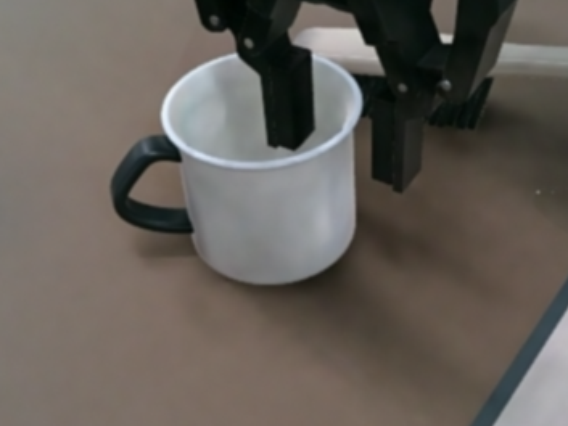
[request] How far off is the white cup at (235, 225) from whoever took this picture?
[A] 39.0 cm
[B] 26.6 cm
[reply] [A]
[request] How far are the white cup at (235, 225) and the white brush at (522, 58) from each other?
[A] 9.4 cm
[B] 20.0 cm
[reply] [B]
[request] What is the Euclidean distance between the surface at (263, 352) and the surface at (129, 4)?
[A] 36.6 cm
[B] 23.8 cm
[C] 56.4 cm
[D] 15.4 cm
[reply] [A]
[request] Depth of the white brush at (522, 58) from the viewer?
[A] 21.5 cm
[B] 9.8 cm
[C] 46.9 cm
[reply] [C]
[request] What's the 3D distance the surface at (509, 159) to the surface at (232, 7)?
[A] 20.4 cm
[B] 35.0 cm
[C] 11.9 cm
[reply] [A]
[request] Which is more close to camera, the surface at (232, 7) or the surface at (509, 159)?
[A] the surface at (509, 159)
[B] the surface at (232, 7)
[reply] [B]
